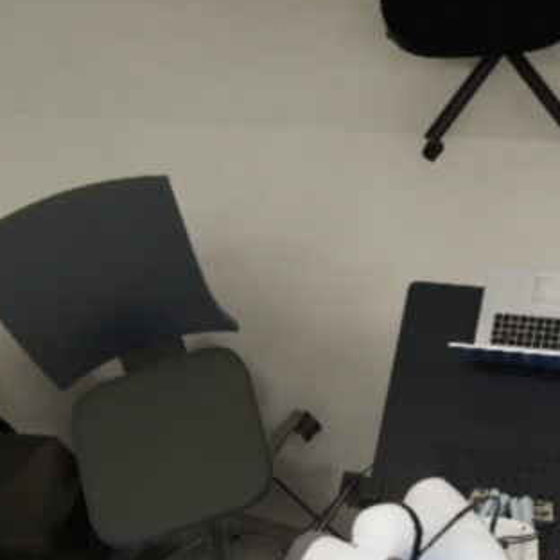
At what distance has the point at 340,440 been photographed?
17.026 feet

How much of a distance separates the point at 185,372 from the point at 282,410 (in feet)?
1.610

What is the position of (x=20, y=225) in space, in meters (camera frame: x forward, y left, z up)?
(4.509, 0.531, 0.112)

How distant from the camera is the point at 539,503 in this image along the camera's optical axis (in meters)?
4.192

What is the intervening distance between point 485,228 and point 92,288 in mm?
1140

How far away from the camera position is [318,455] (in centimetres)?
518.8

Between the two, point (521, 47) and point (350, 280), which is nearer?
point (521, 47)

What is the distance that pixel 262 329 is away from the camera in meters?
5.370

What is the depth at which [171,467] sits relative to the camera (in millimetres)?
4742

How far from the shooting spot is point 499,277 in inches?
174.85

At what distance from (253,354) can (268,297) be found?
0.512 ft

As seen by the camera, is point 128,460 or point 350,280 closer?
point 128,460

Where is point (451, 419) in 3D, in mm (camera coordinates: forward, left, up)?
(4351, -343, -279)

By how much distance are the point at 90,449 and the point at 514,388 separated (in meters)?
1.014

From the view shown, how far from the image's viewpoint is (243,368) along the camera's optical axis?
189.44 inches

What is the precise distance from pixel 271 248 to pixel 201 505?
967 mm

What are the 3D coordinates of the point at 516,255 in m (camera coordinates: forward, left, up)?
(5.282, -0.575, 0.059)

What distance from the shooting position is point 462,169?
17.790 feet

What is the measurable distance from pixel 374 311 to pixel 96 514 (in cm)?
95.1

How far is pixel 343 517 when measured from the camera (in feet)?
16.740
